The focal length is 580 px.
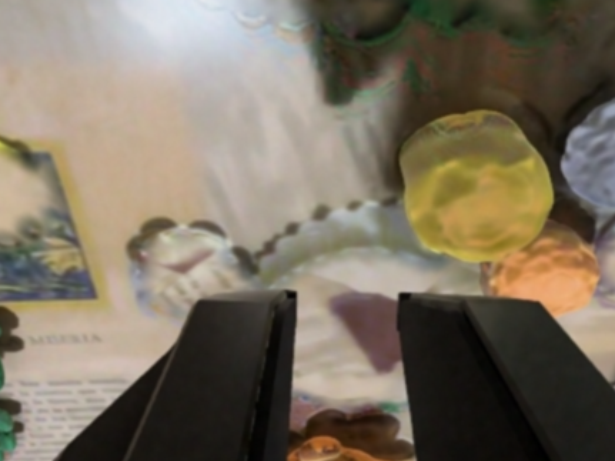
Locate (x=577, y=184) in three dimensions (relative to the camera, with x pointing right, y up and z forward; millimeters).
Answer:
(53, 9, 113)

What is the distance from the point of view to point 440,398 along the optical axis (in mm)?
55

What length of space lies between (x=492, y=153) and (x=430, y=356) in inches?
2.16

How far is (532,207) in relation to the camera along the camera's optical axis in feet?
0.363

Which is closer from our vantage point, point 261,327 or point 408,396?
point 261,327

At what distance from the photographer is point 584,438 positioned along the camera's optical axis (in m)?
0.034

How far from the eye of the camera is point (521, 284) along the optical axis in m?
0.124

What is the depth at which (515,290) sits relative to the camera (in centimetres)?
12.6

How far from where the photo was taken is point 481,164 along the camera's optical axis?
10.3 cm

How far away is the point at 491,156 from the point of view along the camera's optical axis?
10.3 cm

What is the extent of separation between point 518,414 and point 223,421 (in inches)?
0.74

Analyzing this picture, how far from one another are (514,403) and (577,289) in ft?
0.310

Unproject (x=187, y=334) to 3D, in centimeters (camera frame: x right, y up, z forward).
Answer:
(-1.0, -0.8, 4.7)

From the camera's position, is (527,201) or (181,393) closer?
(181,393)

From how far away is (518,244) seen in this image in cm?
11.6

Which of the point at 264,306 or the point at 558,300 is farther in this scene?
the point at 558,300

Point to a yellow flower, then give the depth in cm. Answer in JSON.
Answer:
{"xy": [445, 170], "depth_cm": 10.6}
